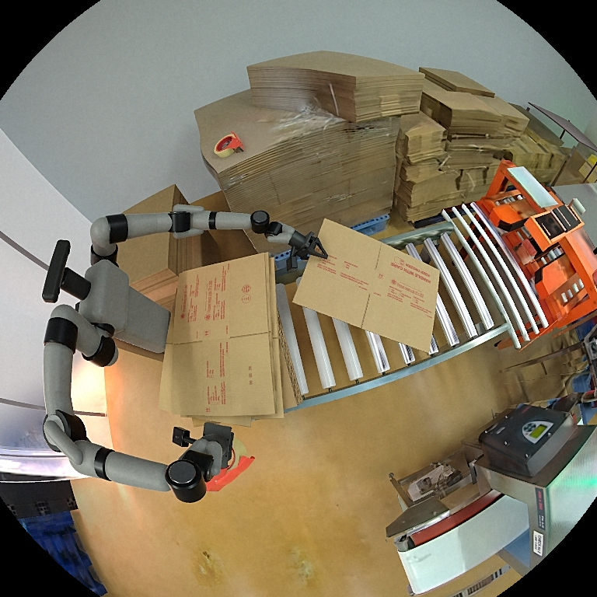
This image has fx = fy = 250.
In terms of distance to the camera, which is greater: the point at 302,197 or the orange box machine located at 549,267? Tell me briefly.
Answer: I think the point at 302,197.
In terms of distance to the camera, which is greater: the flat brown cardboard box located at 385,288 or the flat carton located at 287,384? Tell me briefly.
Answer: I think the flat brown cardboard box.
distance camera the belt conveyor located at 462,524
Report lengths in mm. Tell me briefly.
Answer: The belt conveyor located at 462,524 sits about 513 millimeters away.
